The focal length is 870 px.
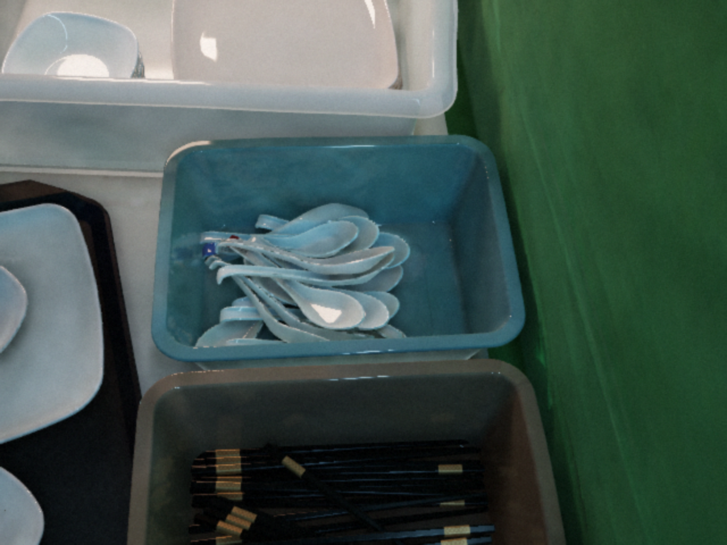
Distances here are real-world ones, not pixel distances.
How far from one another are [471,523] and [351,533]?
0.10 metres

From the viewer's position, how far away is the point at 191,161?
79.2 cm

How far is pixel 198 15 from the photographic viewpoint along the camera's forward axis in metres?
0.96

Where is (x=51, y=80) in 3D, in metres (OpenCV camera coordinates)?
(-0.271, -0.167, 0.753)

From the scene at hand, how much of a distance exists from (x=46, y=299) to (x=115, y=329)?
0.238 ft

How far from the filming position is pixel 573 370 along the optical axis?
25.09 inches

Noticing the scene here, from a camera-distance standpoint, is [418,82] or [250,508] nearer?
[250,508]

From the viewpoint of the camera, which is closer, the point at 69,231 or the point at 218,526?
the point at 218,526

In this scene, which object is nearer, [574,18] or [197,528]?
[574,18]

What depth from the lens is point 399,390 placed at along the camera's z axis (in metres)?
0.68

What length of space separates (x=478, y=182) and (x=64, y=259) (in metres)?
0.39

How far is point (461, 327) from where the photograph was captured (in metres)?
0.80

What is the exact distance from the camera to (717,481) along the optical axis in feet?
1.39

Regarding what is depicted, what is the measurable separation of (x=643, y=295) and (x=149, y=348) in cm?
45.3

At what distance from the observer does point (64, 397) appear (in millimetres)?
727

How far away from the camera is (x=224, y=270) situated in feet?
2.45

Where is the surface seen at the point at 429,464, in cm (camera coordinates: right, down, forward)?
(5.5, 16.0, 71.8)
